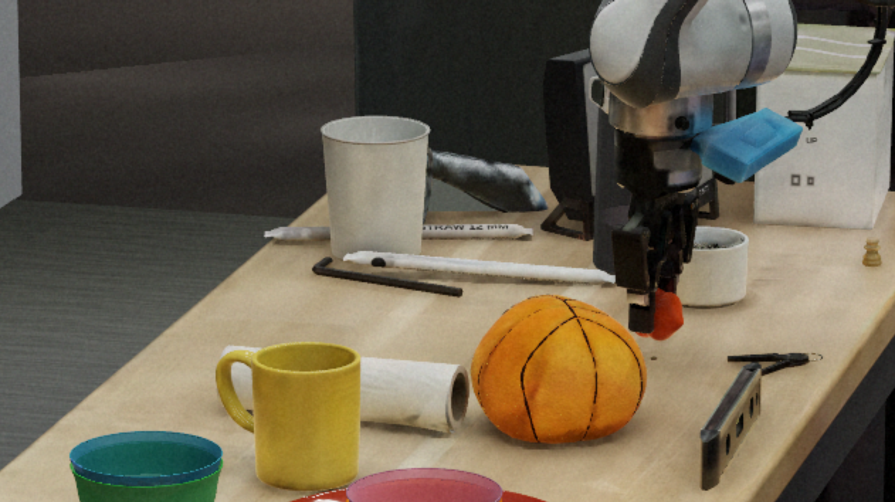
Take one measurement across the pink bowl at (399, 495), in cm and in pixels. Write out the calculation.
Real span ~ 11.6 cm
Edge pixels: (347, 497), (500, 497)
Apparent span = 500 - 347 = 153 px
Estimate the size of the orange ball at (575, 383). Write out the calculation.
Real span ~ 13.8 cm
Edge pixels: (486, 333), (632, 416)
Apparent span = sqrt((632 - 486)**2 + (416 - 333)**2) = 168 px
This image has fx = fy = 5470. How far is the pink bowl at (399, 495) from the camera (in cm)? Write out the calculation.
Distance = focal length * real span / apparent span = 5470 * 11.6 / 153 = 414.7 cm
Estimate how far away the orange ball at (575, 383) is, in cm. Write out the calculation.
Distance = focal length * real span / apparent span = 5470 * 13.8 / 168 = 449.3 cm
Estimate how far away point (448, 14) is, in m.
5.54
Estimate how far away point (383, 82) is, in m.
5.57
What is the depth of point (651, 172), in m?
4.59
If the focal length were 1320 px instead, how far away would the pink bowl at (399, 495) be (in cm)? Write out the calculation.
Distance = focal length * real span / apparent span = 1320 * 11.6 / 153 = 100.1 cm
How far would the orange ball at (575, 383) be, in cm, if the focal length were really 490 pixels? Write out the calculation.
Distance = focal length * real span / apparent span = 490 * 13.8 / 168 = 40.2 cm
